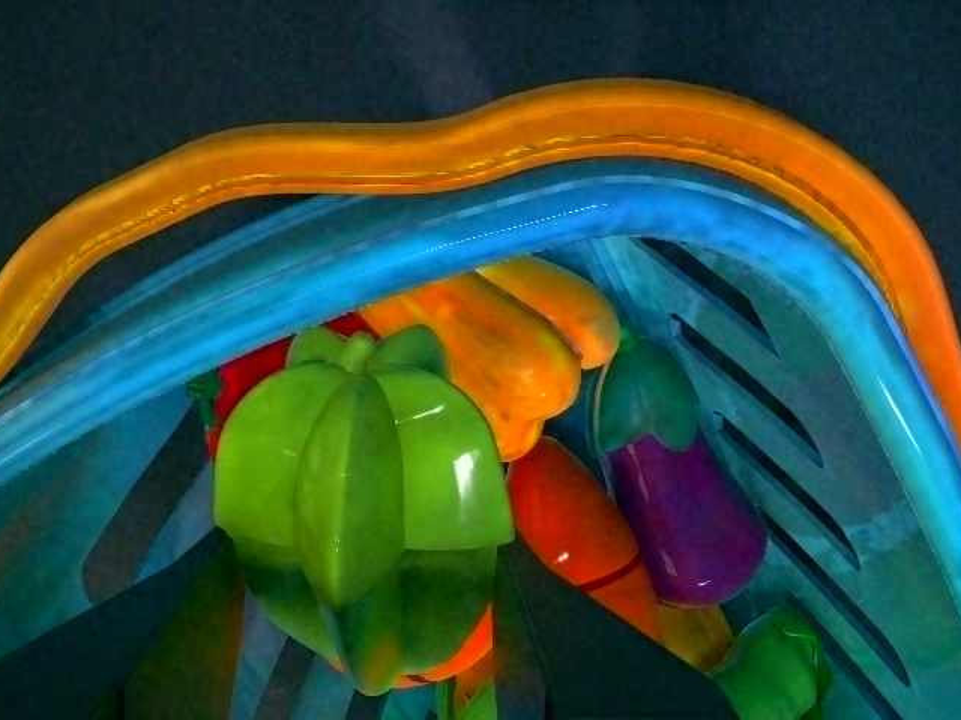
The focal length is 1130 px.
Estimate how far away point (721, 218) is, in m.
0.153
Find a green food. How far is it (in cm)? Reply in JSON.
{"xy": [307, 474], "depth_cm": 17.0}
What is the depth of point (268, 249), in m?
0.173
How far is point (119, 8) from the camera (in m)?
0.269
